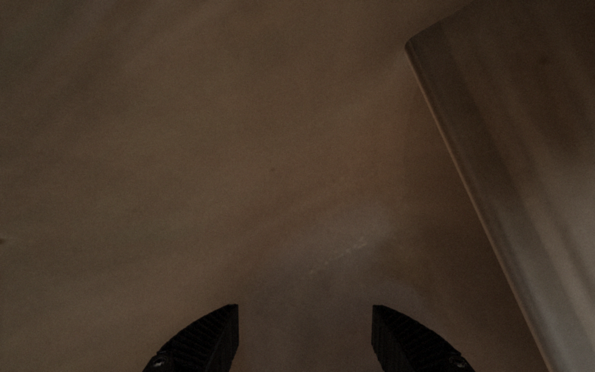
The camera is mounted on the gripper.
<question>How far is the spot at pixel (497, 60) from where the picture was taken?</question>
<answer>About 101 mm.</answer>
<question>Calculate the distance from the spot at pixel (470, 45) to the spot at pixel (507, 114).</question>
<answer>About 31 mm.</answer>
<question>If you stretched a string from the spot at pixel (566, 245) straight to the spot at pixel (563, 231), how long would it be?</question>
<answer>About 5 mm.</answer>
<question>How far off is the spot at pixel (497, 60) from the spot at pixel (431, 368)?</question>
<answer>About 127 mm.</answer>
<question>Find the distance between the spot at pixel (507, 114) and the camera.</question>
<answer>About 101 mm.</answer>
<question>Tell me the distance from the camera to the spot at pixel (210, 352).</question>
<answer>About 115 mm.</answer>
